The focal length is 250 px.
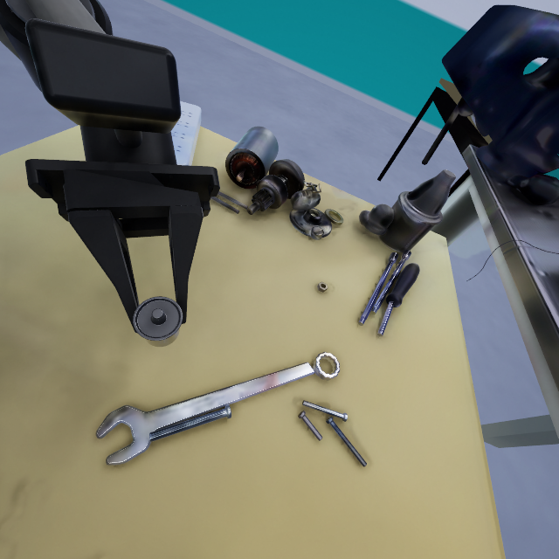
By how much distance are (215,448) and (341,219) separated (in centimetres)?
35.9

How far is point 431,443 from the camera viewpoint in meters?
0.25

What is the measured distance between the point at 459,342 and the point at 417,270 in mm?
112

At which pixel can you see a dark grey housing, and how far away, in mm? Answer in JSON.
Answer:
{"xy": [402, 226], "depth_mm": 389}

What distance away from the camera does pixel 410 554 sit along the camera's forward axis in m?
0.20

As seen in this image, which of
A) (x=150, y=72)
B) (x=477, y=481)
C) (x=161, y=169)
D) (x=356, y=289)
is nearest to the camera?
(x=150, y=72)

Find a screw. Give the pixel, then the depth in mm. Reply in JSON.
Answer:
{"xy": [362, 461], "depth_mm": 219}

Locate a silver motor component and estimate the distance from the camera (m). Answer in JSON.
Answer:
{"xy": [249, 166], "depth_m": 0.377}

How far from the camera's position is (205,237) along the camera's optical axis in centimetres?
32.8

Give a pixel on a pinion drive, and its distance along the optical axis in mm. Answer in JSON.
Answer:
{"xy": [291, 182], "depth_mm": 396}

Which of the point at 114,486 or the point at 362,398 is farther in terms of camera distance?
the point at 362,398

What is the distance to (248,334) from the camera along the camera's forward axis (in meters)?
0.27

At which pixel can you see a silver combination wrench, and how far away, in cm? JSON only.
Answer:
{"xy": [141, 431], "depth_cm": 19.0}

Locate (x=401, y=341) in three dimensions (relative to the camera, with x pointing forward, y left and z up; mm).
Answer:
(314, -152, -78)

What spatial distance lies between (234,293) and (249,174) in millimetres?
203

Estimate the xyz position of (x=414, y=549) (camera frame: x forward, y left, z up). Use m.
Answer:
(0.197, -0.106, -0.212)

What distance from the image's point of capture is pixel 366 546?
19.1 cm

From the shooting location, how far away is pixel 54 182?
0.14 metres

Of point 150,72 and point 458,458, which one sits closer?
point 150,72

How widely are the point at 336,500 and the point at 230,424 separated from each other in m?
0.10

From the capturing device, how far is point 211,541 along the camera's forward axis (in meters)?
0.17

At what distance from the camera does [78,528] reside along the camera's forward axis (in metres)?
0.16

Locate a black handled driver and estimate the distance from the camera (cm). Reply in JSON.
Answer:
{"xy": [391, 299], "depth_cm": 33.4}
